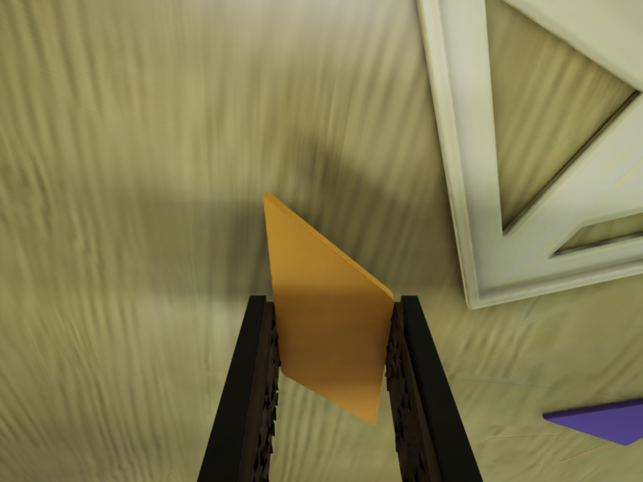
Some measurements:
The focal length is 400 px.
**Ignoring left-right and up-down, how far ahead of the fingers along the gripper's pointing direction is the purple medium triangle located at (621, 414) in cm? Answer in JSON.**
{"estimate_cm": 3.2}

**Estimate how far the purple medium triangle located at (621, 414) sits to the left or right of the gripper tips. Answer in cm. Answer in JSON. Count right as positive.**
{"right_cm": 14.2}

